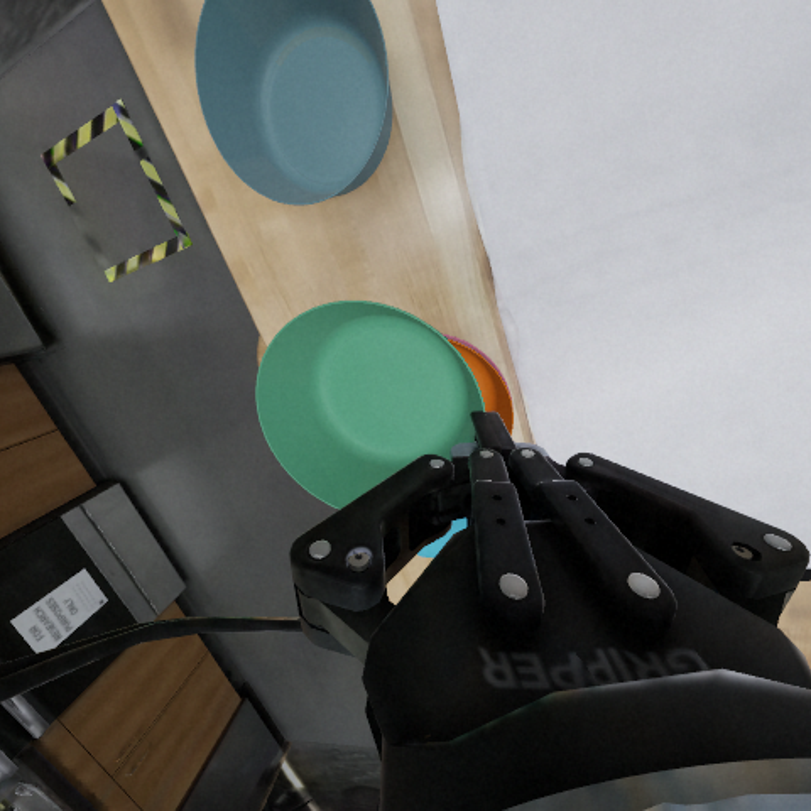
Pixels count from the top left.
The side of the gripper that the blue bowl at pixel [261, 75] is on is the left.
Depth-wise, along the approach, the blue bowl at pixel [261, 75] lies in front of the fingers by 15.6 centimetres.
